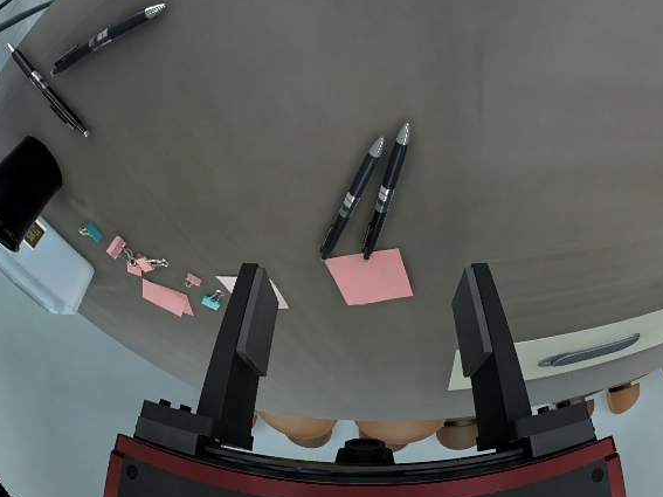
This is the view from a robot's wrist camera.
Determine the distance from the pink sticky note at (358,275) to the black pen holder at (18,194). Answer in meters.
Approximately 0.374 meters
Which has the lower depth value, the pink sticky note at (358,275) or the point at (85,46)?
The point at (85,46)
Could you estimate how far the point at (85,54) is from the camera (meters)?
Approximately 0.148 meters
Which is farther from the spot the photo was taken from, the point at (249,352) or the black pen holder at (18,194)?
The black pen holder at (18,194)
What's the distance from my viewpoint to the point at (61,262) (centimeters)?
Approximately 36.4 centimeters
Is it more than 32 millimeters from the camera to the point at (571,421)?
Yes
